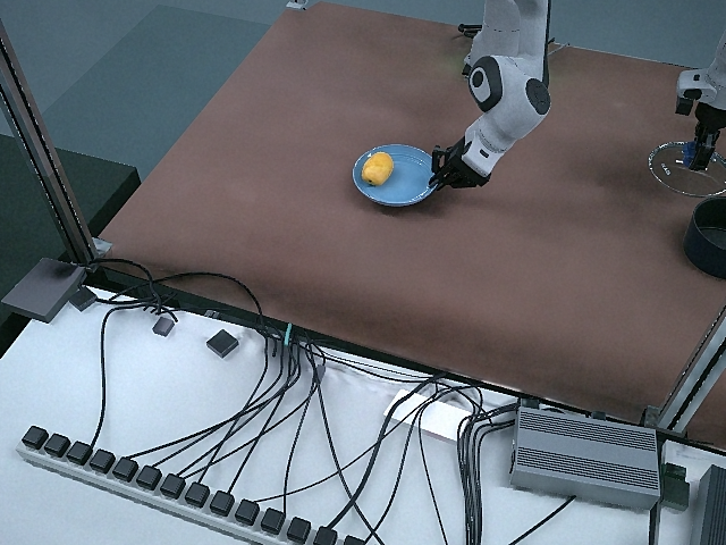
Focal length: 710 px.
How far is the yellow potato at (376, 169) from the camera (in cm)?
170.4
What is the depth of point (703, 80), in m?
1.356
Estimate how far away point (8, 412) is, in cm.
129.2
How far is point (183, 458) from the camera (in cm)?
123.1
